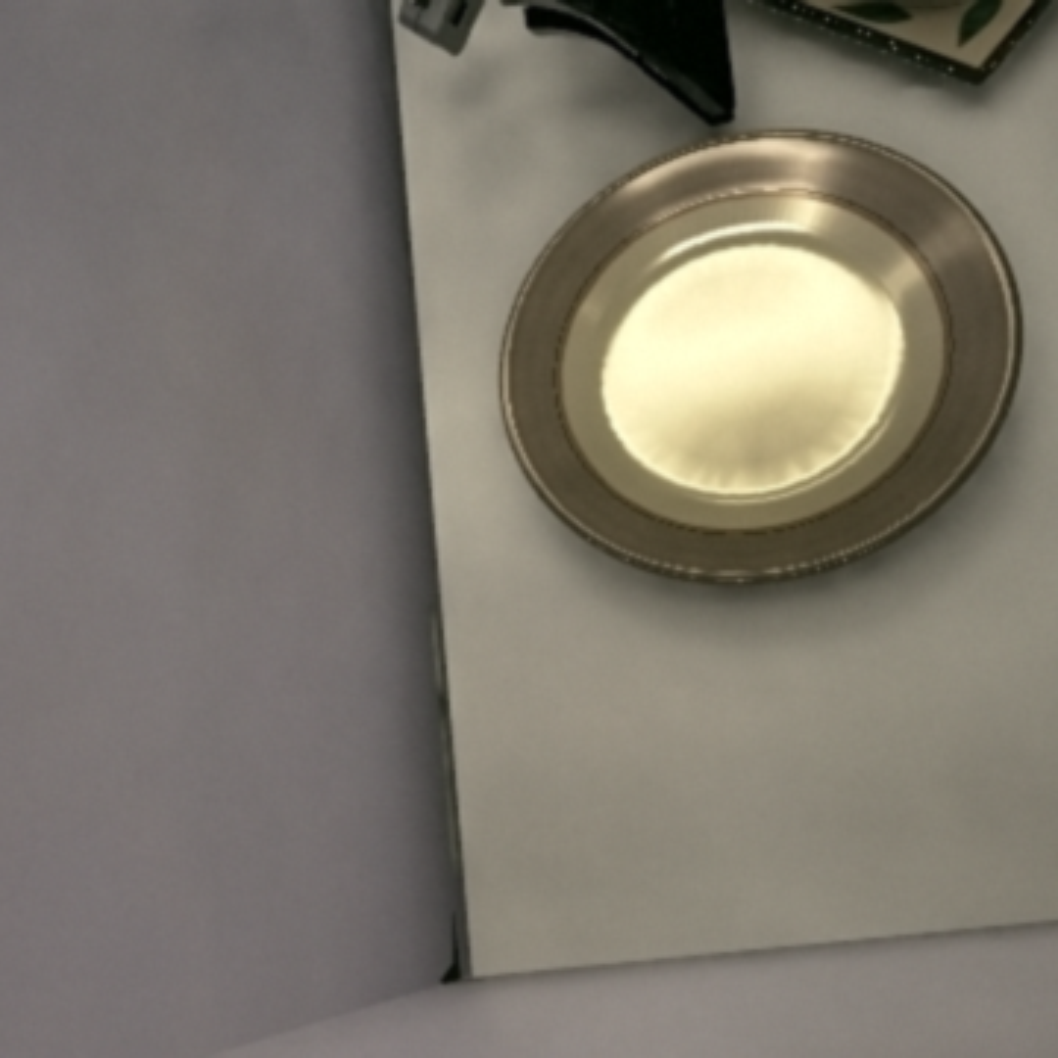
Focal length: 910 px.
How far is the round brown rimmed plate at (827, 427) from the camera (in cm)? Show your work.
Physical size ~ 22.5 cm
Edges: (499, 357), (1021, 357)
Size in the image = 1021 - 499 = 522 px
Depth = focal length * physical size / size in the image = 910 * 22.5 / 522 = 39.2 cm
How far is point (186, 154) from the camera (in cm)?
36.0
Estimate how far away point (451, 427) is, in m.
0.475
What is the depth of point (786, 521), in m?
0.386
